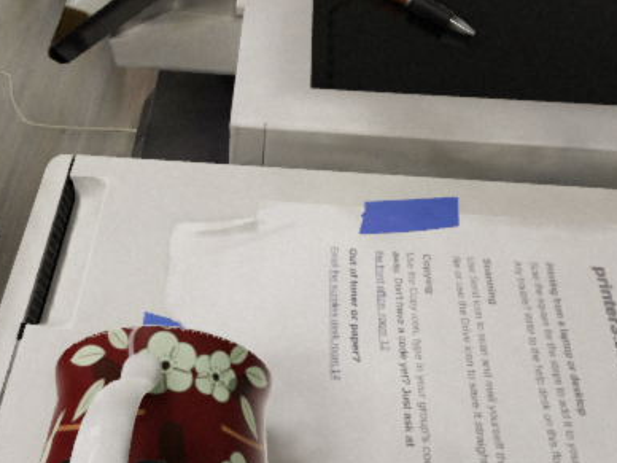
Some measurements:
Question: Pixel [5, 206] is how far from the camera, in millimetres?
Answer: Maybe 1343 mm.

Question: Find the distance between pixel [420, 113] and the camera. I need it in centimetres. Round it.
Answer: Roughly 33 cm.

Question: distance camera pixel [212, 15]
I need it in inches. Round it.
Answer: Estimated at 16 in.

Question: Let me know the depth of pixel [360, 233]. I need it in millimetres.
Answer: About 295 mm.

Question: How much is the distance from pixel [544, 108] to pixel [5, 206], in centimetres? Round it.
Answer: Around 150 cm.

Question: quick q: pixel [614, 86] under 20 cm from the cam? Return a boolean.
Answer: False

